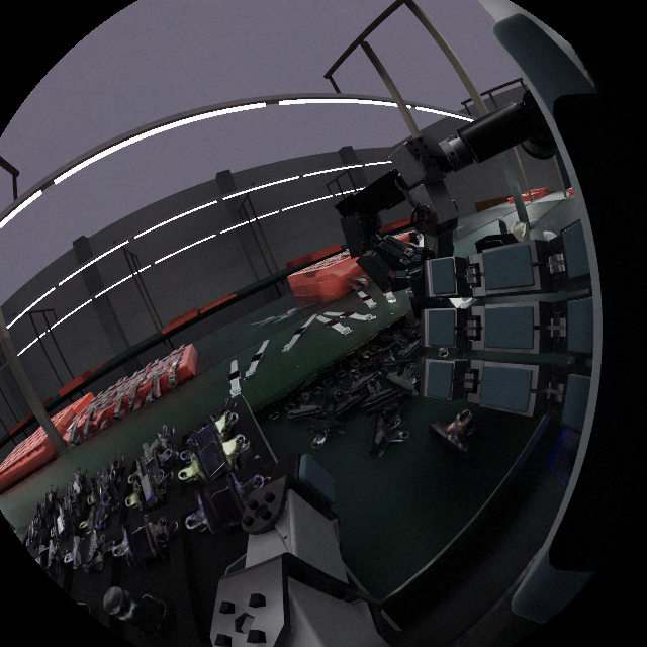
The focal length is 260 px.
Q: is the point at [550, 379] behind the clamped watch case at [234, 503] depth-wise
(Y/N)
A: N
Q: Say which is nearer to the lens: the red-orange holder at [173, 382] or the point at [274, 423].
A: the point at [274, 423]
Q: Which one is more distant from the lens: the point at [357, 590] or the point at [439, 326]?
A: the point at [439, 326]
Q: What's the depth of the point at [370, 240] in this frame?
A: 34.7cm
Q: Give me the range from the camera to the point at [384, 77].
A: 94.5cm
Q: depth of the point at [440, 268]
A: 14.5cm
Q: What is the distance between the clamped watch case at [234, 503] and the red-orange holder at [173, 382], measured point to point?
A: 60.5cm
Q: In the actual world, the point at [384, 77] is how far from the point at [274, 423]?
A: 169.5cm
